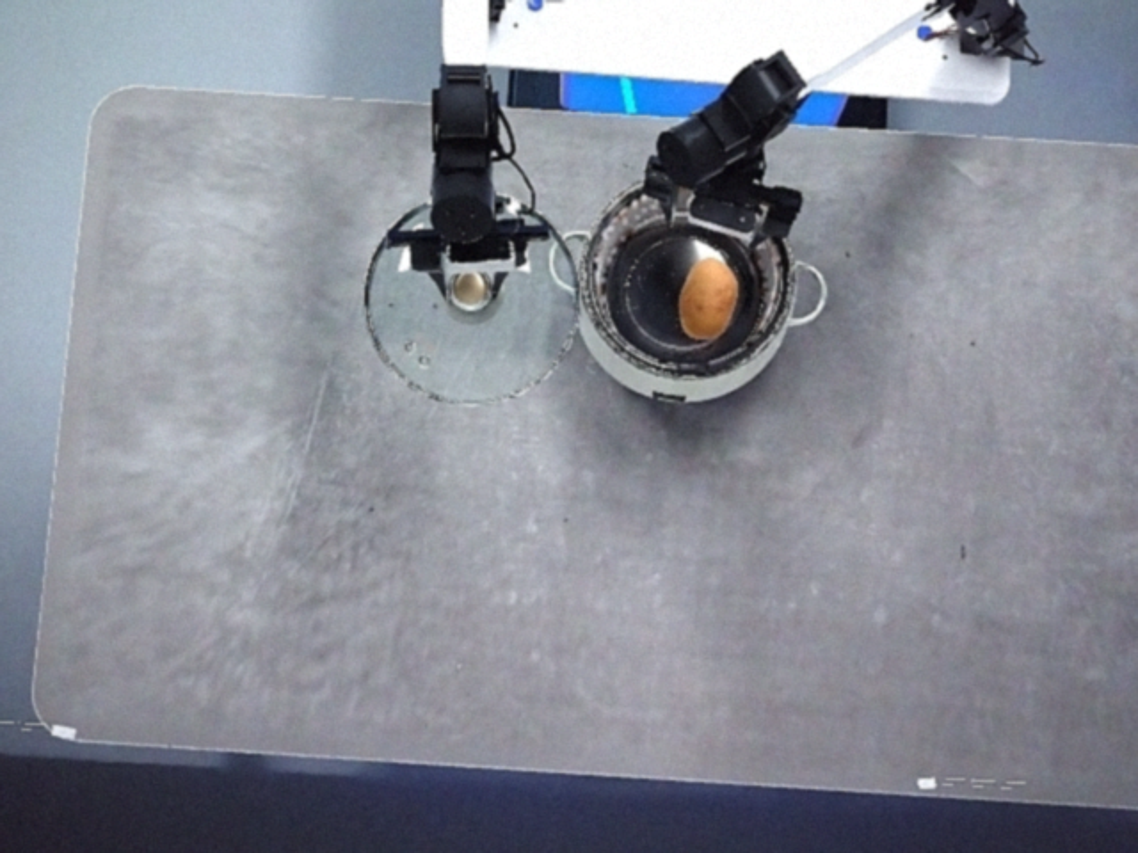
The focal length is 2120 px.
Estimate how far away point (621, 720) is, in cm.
238.4
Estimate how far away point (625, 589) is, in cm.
241.1
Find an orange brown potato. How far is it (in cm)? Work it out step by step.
Location: (712, 308)
Edge pixels: (692, 337), (723, 261)
Size in pixels = sqrt((723 - 692)**2 + (337 - 261)**2) = 82 px
Real size ~ 9.4 cm
Distance from the camera = focal length * real size / size in pixels = 2120 * 9.4 / 82 = 243.0 cm
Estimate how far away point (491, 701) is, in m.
2.387
